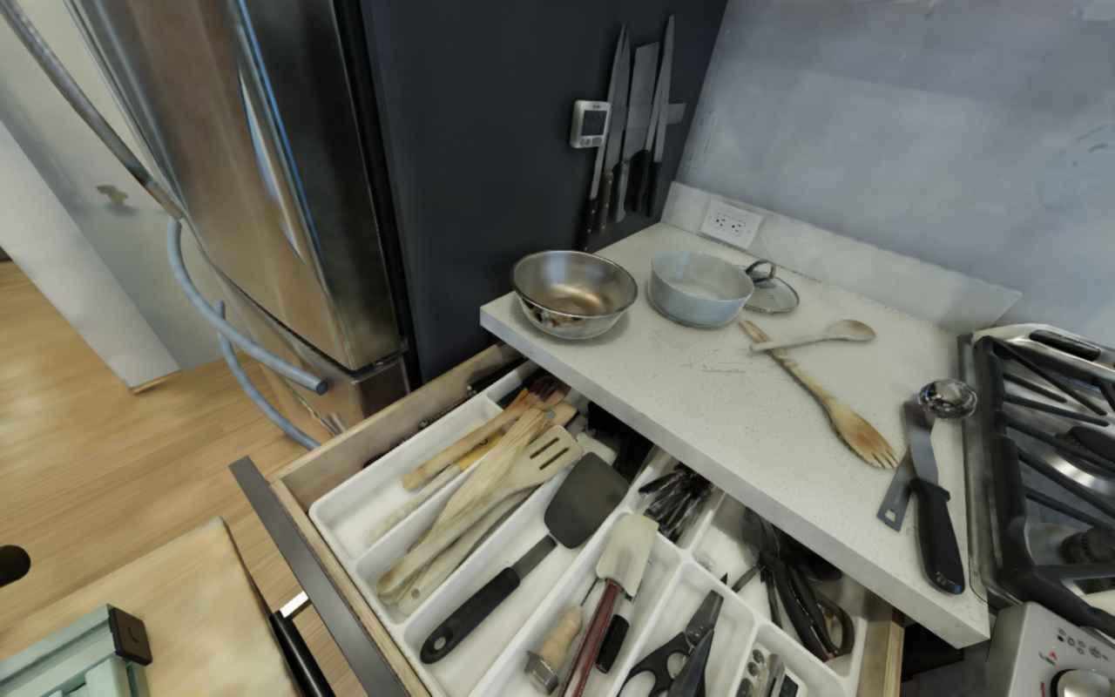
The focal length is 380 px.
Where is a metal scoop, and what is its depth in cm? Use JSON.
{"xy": [944, 405], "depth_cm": 54.9}
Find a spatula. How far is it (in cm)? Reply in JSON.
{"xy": [620, 546], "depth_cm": 46.8}
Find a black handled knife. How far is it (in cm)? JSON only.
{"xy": [935, 546], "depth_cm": 37.3}
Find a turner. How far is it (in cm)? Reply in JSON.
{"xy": [586, 484], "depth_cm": 51.9}
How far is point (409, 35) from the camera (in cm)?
35.8
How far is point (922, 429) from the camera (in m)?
0.508
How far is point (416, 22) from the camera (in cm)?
35.7
